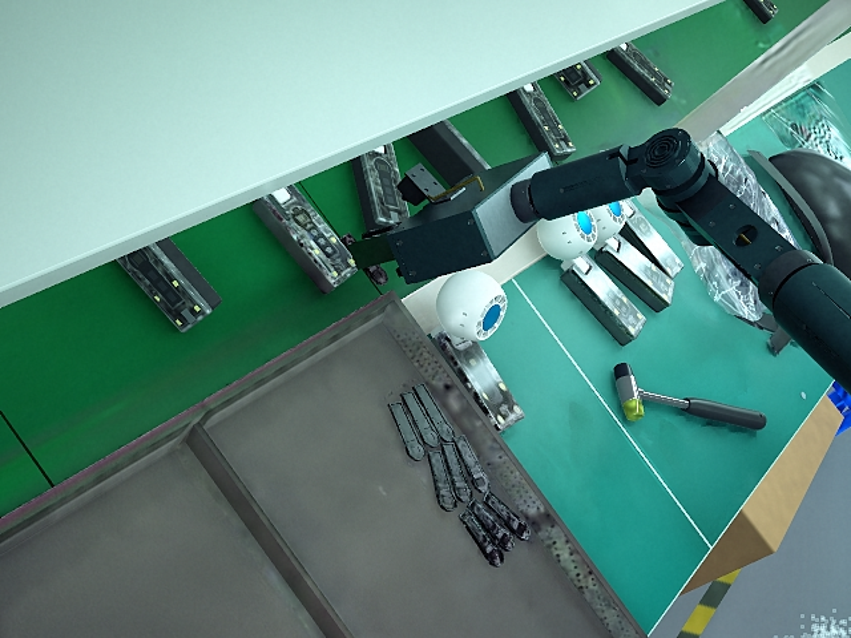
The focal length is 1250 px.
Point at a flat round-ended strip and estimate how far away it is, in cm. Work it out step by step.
Location: (419, 388)
Edge pixels: (418, 384), (451, 442)
Span in the image = √((451 − 418)² + (442 − 384)²) = 67 px
Physical span ≈ 6.0 cm
Depth = focal length × physical span / span in the image = 1250 × 6.0 / 67 = 111.9 cm
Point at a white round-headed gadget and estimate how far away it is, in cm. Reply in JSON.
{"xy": [575, 234], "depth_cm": 131.2}
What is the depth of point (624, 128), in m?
1.639
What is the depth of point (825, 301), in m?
0.787
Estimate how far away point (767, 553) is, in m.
2.050
